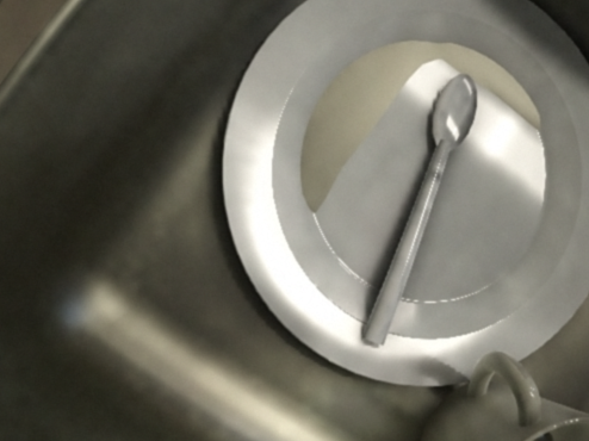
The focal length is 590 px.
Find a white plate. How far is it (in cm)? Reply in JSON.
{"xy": [558, 222], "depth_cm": 34.2}
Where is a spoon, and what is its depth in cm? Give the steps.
Location: (451, 106)
Edges: (380, 344), (467, 74)
Size in the image = √((467 − 380)² + (344 − 74)²) = 284 px
Actual size ≈ 16.4 cm
Distance from the camera = focal length × actual size / size in the image = 590 × 16.4 / 284 = 34.1 cm
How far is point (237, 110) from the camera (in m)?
0.307
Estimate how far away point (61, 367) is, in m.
0.255
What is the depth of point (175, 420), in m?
0.280
